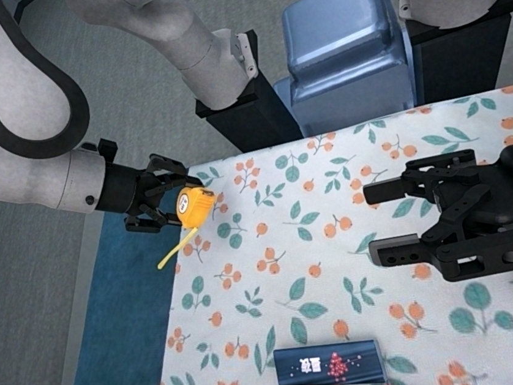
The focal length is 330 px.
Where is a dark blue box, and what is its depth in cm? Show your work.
Location: (366, 361)
Edges: (276, 371), (383, 360)
Size in pixels = sqrt((383 - 276)^2 + (371 - 360)^2) = 108 px
Actual size ≈ 16.1 cm
Distance from the camera = focal length * actual size / size in pixels = 330 * 16.1 / 108 = 49.2 cm
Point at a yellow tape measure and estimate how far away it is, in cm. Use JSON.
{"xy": [196, 202], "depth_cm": 54.2}
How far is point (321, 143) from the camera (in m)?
0.667
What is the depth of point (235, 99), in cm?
79.5
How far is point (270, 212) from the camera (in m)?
0.671
